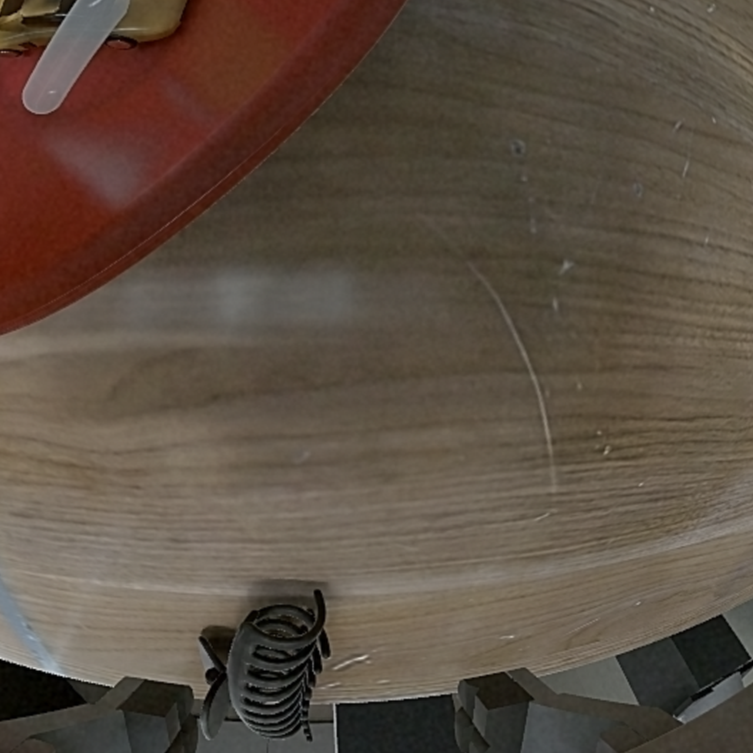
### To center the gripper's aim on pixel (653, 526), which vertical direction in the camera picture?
up

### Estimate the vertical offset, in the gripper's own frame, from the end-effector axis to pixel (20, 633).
2.0 inches down

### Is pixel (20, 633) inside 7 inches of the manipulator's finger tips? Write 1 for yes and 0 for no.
0

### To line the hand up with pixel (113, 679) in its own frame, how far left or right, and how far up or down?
5.1 inches left / 3.1 inches down

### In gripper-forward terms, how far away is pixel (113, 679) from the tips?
5.7 inches

